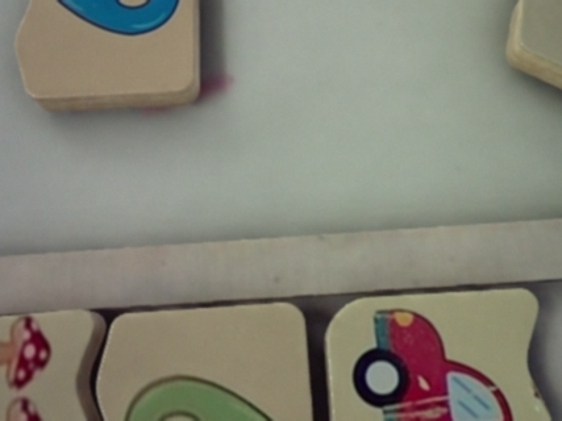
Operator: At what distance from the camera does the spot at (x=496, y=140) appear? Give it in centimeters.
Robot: 9.9
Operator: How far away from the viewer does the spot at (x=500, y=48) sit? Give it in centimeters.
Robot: 10.3
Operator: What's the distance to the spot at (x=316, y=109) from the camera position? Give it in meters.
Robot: 0.100
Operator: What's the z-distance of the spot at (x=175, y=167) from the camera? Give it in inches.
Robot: 3.9
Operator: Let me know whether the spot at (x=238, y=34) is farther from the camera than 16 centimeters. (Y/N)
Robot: N
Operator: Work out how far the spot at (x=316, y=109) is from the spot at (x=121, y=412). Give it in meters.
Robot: 0.053
